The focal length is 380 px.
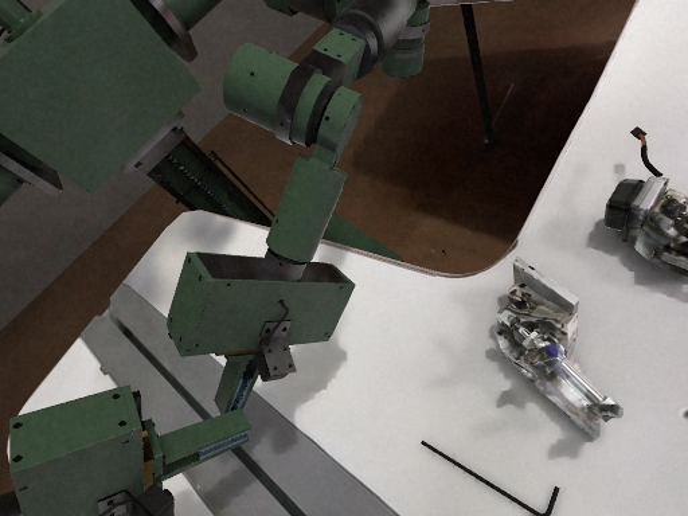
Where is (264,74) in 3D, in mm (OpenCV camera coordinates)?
(-57, -131, 270)

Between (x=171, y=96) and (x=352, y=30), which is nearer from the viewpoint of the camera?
(x=352, y=30)

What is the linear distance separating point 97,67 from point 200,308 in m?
0.521

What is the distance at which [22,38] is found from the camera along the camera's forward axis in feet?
1.702

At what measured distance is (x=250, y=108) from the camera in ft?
0.923

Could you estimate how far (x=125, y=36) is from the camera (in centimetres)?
58.2

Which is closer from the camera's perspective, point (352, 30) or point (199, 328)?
point (199, 328)

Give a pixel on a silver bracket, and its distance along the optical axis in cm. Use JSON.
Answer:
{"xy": [554, 317], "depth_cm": 35.4}

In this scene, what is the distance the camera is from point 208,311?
0.284 metres

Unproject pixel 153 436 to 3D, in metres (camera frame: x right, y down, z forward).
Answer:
(-0.153, 0.144, 0.306)

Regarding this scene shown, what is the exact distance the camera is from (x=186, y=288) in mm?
292

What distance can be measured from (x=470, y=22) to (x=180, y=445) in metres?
1.360

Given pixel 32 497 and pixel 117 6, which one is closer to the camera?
pixel 32 497

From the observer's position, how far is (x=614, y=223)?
1.296 feet

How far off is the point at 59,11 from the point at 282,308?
0.551 metres

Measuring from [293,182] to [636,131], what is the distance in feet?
1.274

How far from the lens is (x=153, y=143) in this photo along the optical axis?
680 mm

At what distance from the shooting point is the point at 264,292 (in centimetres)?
30.7
